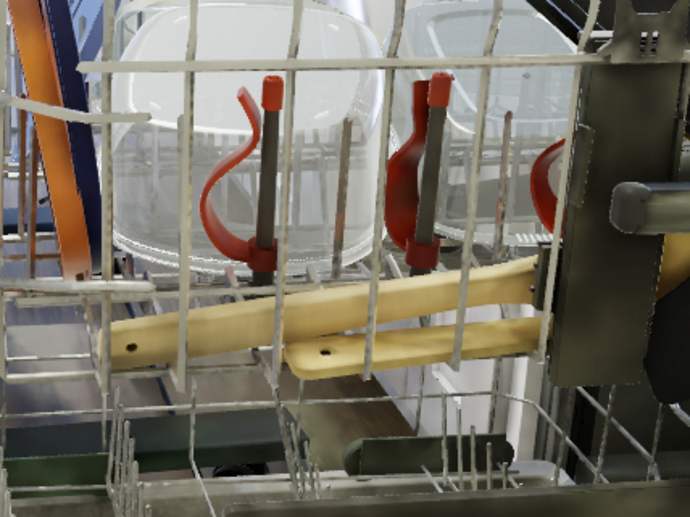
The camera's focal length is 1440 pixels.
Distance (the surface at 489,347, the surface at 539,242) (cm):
5.2
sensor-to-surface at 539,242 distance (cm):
63.9
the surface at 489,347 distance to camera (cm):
65.1
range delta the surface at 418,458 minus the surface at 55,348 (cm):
-73.8
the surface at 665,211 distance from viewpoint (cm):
60.0
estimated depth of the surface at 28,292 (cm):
68.9
